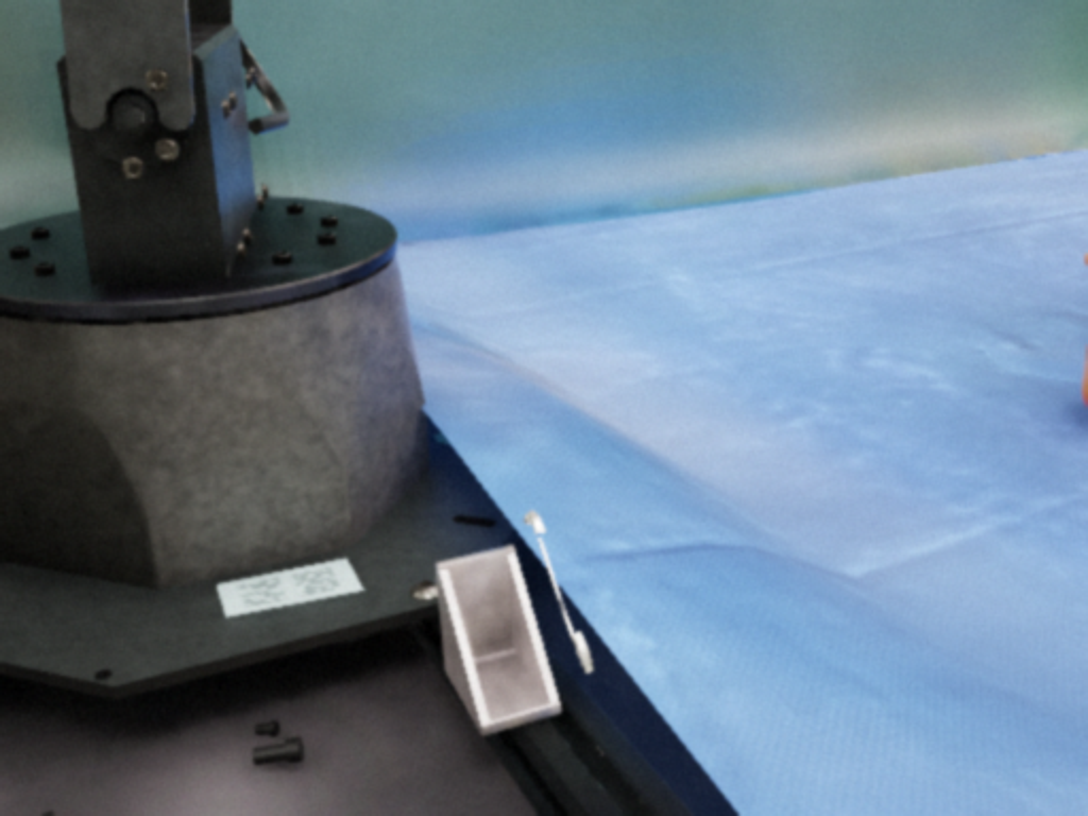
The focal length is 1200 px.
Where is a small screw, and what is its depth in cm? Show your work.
Pixel: (290, 755)
Endpoints: (253, 751), (303, 748)
Size in pixels = sqrt((303 - 253)^2 + (751 - 748)^2) = 50 px
Physical size ≈ 1.2 cm
Distance from the camera = focal length * physical size / size in pixels = 1200 * 1.2 / 50 = 28.8 cm
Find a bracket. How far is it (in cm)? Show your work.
Pixel: (479, 606)
Endpoints: (464, 556), (514, 726)
Size in pixels = sqrt((514 - 464)^2 + (726 - 556)^2) = 177 px
Physical size ≈ 3.9 cm
Distance from the camera = focal length * physical size / size in pixels = 1200 * 3.9 / 177 = 26.4 cm
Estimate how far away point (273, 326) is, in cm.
30.3
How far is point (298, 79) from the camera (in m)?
0.748
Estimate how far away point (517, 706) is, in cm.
26.6
